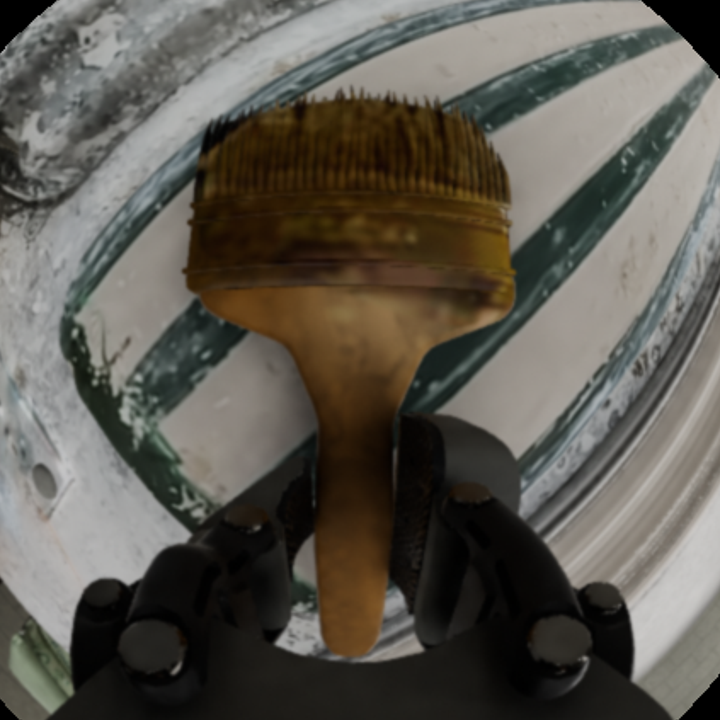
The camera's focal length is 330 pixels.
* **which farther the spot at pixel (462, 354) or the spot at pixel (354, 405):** The spot at pixel (462, 354).
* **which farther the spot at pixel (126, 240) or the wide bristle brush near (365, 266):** The spot at pixel (126, 240).
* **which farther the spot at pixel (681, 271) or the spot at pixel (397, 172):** The spot at pixel (681, 271).
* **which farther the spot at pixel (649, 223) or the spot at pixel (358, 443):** The spot at pixel (649, 223).
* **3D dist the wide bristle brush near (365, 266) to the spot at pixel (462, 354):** 5.3cm.
